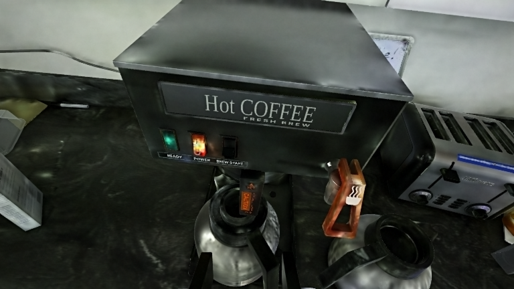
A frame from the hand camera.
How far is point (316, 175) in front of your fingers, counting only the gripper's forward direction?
9.1 cm

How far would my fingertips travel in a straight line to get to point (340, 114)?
12.9 cm

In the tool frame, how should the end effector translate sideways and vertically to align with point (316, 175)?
right by 6.9 cm / up by 3.1 cm

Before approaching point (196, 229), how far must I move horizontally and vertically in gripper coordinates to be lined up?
left by 10.4 cm / down by 12.1 cm

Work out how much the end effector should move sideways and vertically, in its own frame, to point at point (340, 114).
right by 7.2 cm / up by 9.9 cm

